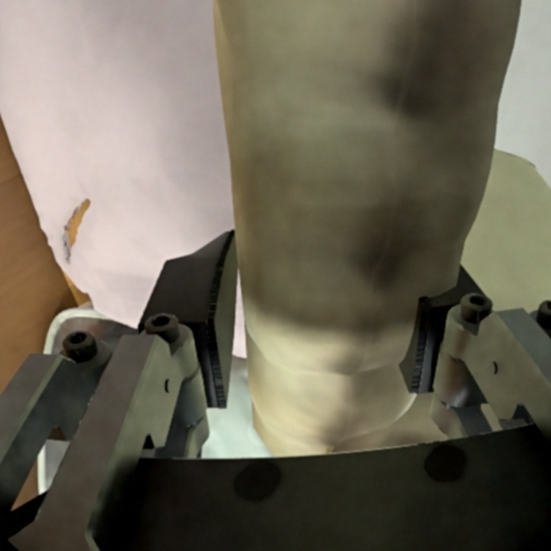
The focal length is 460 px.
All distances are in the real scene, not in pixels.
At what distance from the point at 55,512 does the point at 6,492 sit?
1.0 centimetres

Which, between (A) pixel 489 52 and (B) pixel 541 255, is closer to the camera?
(A) pixel 489 52

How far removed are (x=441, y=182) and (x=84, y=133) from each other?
0.52 m

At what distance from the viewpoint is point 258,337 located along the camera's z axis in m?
0.09

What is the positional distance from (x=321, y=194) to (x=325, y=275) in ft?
0.05

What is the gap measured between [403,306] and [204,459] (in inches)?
1.79

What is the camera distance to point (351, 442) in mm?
109

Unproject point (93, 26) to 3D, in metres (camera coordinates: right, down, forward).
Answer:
(-0.185, -0.253, 0.398)

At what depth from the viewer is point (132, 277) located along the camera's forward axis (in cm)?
59.9

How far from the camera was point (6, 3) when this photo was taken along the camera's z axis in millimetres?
420

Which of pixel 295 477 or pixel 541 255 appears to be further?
pixel 541 255

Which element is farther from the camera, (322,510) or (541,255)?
(541,255)

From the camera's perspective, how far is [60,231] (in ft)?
2.03

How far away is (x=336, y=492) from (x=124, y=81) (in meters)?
0.47

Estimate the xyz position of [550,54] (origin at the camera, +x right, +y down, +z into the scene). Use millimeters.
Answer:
(343, -264, 454)

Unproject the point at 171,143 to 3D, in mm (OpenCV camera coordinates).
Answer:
(-105, -134, 448)

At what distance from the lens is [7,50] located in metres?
0.46

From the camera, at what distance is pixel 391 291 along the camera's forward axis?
3.02 inches

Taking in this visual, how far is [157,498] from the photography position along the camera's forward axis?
0.141 feet

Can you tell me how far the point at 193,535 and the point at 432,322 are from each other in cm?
5.5

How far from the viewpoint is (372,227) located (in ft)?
0.22
